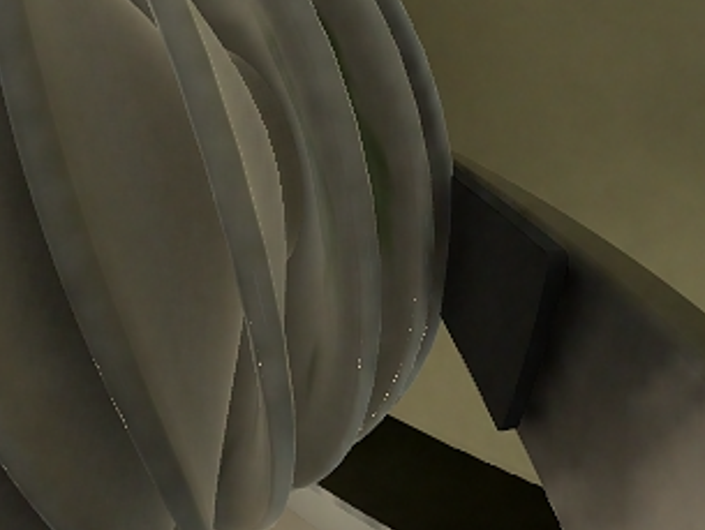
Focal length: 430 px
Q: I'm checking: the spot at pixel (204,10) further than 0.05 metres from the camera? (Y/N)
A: Y.
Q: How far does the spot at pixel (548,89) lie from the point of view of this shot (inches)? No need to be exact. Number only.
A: 5
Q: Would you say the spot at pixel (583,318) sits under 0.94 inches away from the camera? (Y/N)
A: N.
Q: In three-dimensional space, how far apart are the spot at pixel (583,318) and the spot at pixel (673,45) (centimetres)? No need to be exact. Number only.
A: 11
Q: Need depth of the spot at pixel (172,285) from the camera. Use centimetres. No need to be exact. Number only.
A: 4
